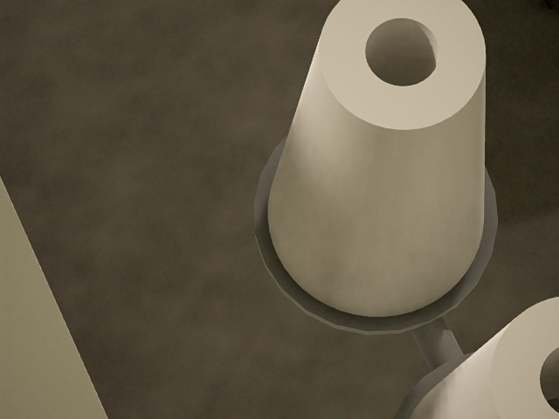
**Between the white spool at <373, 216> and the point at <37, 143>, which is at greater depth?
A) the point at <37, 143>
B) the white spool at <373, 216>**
A)

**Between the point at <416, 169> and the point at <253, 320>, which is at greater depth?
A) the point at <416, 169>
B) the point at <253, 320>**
B)

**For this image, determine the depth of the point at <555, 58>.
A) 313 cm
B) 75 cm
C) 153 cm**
C)

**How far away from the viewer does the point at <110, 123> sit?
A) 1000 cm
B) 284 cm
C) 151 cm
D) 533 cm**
C)

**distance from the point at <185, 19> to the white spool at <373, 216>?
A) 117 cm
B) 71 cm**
A)

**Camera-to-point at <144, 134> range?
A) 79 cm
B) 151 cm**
B)

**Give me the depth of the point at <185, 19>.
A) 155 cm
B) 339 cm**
A)

